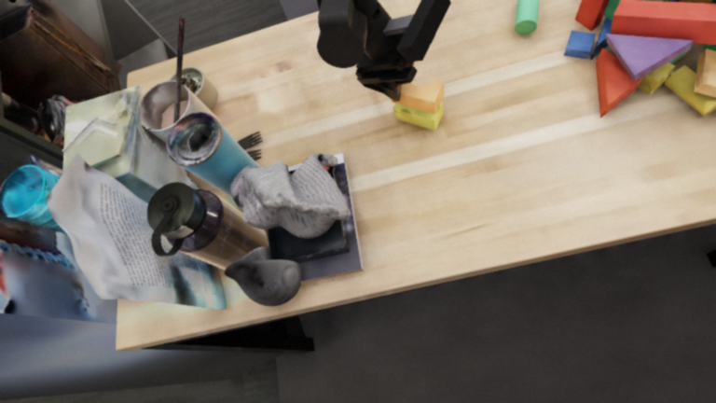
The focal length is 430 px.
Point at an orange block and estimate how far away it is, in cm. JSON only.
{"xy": [427, 103], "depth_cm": 67.1}
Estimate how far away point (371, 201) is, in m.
0.727
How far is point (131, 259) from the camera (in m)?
0.554
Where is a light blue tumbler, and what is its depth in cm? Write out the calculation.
Position in the image: (228, 160)
Endpoints: (206, 181), (236, 142)
Span in pixels = √((236 − 206)² + (181 − 142)²) = 49 px
True span ≈ 7.7 cm
Depth = focal length × true span / span in pixels = 430 × 7.7 / 49 = 67.6 cm
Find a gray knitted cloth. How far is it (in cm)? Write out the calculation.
Position in the image: (312, 213)
Endpoints: (242, 209), (341, 190)
Span in pixels = √((341 − 242)² + (209 − 190)²) = 101 px
True span ≈ 15.5 cm
Depth = focal length × true span / span in pixels = 430 × 15.5 / 101 = 66.0 cm
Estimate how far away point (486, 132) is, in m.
0.722
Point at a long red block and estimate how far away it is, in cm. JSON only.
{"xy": [657, 16], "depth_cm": 59.6}
